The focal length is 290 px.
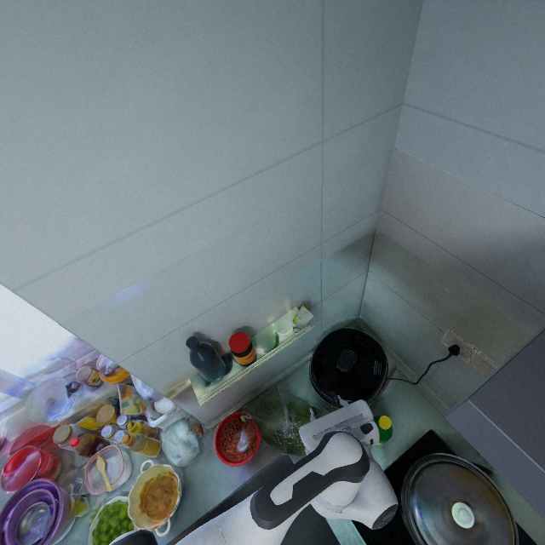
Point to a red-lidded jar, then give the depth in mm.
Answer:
(243, 353), 799 mm

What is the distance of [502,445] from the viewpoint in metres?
0.27

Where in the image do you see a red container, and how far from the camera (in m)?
(18, 468), 1.137 m

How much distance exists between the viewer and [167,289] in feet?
2.02

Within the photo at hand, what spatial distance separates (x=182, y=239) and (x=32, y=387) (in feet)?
4.04

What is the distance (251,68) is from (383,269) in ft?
2.59

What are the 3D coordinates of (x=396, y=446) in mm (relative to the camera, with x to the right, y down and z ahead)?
(465, 654, 1092)

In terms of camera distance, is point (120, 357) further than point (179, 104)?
Yes

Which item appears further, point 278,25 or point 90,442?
point 90,442

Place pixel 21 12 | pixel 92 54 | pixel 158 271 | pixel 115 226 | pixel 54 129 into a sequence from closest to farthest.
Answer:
1. pixel 21 12
2. pixel 92 54
3. pixel 54 129
4. pixel 115 226
5. pixel 158 271

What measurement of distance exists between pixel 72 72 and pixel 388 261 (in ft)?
3.01

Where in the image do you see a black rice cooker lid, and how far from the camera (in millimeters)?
(354,362), 1035 millimeters

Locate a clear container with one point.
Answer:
(119, 473)

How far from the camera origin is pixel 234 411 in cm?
123.4

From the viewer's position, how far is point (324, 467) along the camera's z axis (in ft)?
1.78

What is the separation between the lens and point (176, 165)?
0.46 metres

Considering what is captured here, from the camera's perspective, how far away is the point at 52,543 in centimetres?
97.7

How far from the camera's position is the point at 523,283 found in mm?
621

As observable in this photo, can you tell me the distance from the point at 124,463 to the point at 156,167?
1177 millimetres

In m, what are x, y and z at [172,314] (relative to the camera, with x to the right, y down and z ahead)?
(-0.232, 0.098, 0.673)

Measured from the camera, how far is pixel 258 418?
3.778 ft

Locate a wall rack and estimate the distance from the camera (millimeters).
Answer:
[262, 344], 906 millimeters
